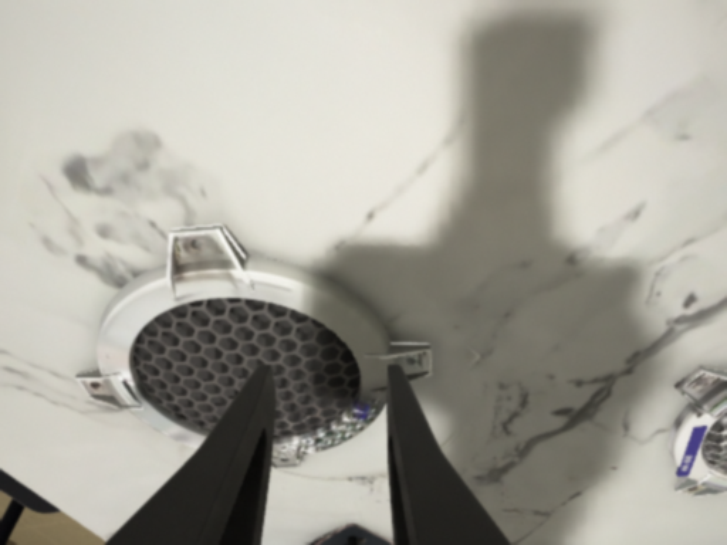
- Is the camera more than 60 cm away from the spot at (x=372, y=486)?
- No
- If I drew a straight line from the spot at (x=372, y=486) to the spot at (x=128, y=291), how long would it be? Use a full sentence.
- The spot at (x=372, y=486) and the spot at (x=128, y=291) sit about 16.2 cm from each other.
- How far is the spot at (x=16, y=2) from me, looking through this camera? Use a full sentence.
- The range from the camera to the spot at (x=16, y=2) is 12.5 cm.
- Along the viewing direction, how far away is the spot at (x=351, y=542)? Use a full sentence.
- The camera's distance to the spot at (x=351, y=542) comes out to 29.6 cm.
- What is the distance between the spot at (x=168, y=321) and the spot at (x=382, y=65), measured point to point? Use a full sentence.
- The distance from the spot at (x=168, y=321) to the spot at (x=382, y=65) is 11.8 cm.
